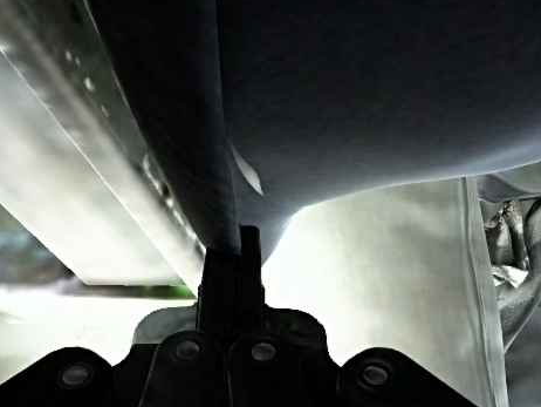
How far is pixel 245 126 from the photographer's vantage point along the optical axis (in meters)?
0.134

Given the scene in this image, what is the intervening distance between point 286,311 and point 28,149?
0.094 metres

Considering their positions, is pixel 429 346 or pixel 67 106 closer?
pixel 67 106

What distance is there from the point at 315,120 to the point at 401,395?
0.175ft

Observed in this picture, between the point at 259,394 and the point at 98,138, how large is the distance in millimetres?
81

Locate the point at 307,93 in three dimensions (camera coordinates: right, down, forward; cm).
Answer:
(0.7, -2.0, 12.9)

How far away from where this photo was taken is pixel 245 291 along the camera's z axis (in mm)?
140

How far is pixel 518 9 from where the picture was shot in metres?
0.124

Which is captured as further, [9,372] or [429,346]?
[9,372]

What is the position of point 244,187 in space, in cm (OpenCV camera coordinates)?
(-0.6, -0.4, 17.0)

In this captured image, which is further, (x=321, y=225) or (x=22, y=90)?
(x=321, y=225)

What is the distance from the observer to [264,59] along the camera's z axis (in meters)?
0.119

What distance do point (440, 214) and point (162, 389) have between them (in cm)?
36.1

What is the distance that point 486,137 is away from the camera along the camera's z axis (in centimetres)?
15.6

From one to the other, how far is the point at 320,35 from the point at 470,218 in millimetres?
367

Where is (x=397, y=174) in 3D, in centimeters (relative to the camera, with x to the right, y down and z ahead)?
(3.1, -0.7, 17.7)

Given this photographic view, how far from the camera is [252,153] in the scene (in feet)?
0.483

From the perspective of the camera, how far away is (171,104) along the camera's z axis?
113 millimetres

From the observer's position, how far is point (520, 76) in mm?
137

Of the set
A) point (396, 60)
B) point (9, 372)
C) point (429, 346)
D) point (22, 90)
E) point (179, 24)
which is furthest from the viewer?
point (9, 372)

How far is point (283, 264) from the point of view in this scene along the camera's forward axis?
1.377 feet

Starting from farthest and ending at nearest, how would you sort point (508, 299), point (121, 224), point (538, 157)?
1. point (508, 299)
2. point (121, 224)
3. point (538, 157)

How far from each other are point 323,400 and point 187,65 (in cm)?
5.9
